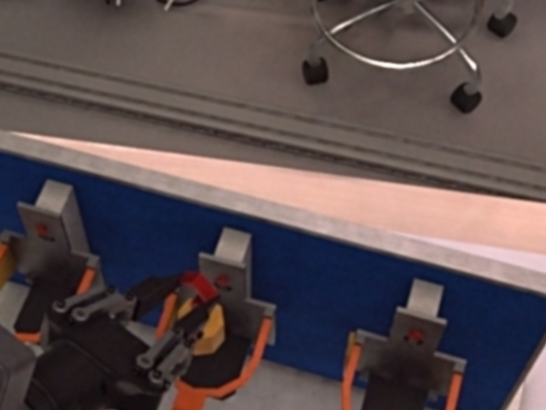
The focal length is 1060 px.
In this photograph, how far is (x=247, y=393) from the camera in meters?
1.026

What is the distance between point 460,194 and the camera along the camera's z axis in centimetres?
117.2

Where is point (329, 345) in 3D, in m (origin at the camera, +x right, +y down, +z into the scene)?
(0.050, 0.126, 0.954)

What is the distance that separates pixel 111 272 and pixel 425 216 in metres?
0.371

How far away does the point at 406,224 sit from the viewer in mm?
1151

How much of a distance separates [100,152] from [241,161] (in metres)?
0.748

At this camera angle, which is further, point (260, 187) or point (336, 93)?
point (336, 93)

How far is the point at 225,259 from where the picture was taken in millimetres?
791

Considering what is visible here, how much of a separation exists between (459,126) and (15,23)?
88.5cm

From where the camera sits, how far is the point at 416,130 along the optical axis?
1968mm

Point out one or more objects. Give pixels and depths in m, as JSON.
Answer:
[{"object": "cradle", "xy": [400, 357], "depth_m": 0.838}]

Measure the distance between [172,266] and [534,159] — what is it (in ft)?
3.860

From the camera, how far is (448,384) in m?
0.854

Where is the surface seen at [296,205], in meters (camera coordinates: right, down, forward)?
(0.025, 0.001, 1.160)

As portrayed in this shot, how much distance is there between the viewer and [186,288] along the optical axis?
2.777 feet

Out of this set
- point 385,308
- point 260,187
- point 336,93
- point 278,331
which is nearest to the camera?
point 385,308

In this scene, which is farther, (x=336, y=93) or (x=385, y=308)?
(x=336, y=93)

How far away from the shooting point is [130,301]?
68.6 centimetres
